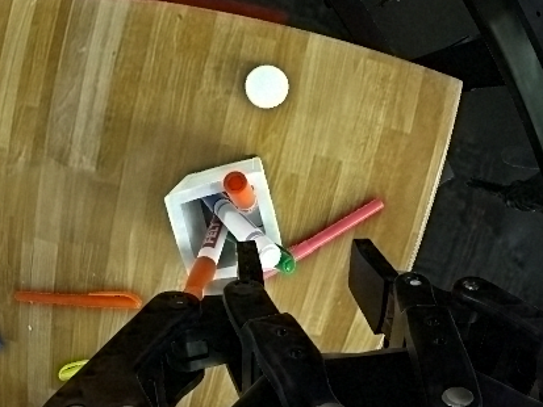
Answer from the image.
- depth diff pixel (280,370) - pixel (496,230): -1121 mm
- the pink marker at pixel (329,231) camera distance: 381 mm
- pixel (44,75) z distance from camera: 351 mm
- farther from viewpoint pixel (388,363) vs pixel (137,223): Pixel (137,223)
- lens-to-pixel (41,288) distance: 391 mm
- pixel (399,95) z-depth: 370 mm
